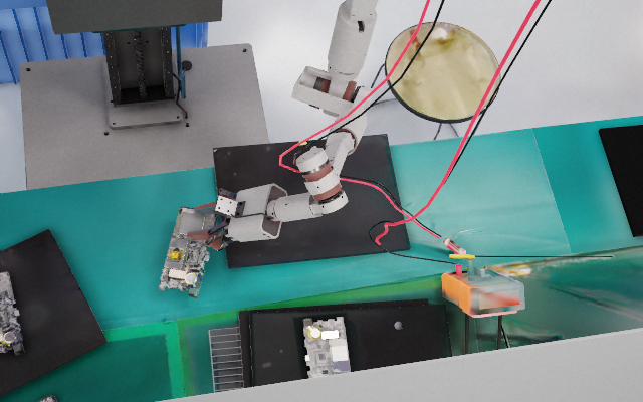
> What depth would a depth sensor at the camera report for the black tray at pixel <35, 278>?
~165 centimeters.
> What depth would a depth sensor at the camera report for the orange multimeter at pixel <466, 293>?
~157 centimeters.
> What depth would a depth sensor at the camera report for the circuit board at pixel <189, 275>?
~164 centimeters.
> What depth would a depth sensor at the camera report for point <64, 68>?
~226 centimeters.
> What depth would a depth sensor at the camera report for point <642, 4>?
~306 centimeters.
> What depth would a depth sensor at the camera report for point <375, 166>?
~183 centimeters.
> Is it more than 70 centimeters from the camera to point <146, 382>?
Yes.
> Checking: how far is point <117, 314> from my camera right now?
~166 centimeters.
